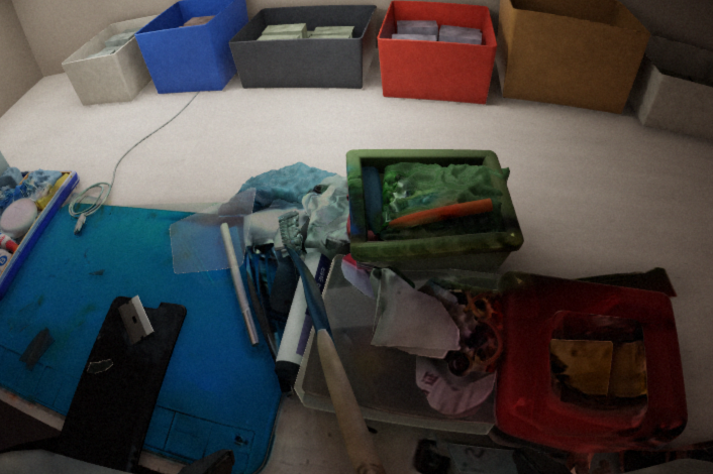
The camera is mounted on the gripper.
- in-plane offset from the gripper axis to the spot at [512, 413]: Right 7.1 cm, then down 5.0 cm.
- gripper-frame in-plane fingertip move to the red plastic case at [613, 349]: Right 13.1 cm, then down 2.2 cm.
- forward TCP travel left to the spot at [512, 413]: 8.1 cm.
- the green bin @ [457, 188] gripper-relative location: Right 5.4 cm, then up 5.1 cm, then forward 18.1 cm.
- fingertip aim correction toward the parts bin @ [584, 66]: Right 22.8 cm, then up 16.7 cm.
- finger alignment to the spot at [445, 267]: Right 4.6 cm, then up 0.2 cm.
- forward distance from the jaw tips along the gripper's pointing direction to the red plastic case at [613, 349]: 9.3 cm.
